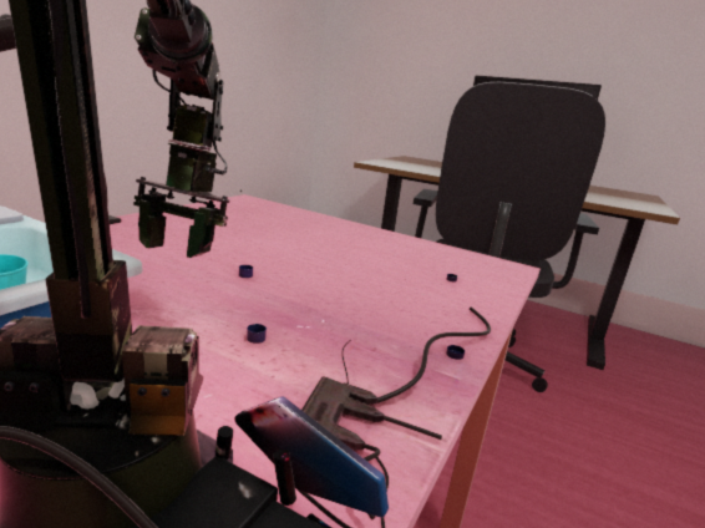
**Question:** Any idea how far pixel (47, 19) is from the blue slab seen at (280, 422)?
A. 49.3 cm
B. 23.4 cm
**Answer:** B

**Question:** Relative to pixel (47, 19), how far back does pixel (163, 178) sit?
A. 327.2 cm
B. 201.0 cm
**Answer:** B

**Question:** Depth-wise, which is further back, pixel (193, 351) or pixel (178, 197)?
A. pixel (193, 351)
B. pixel (178, 197)
**Answer:** B

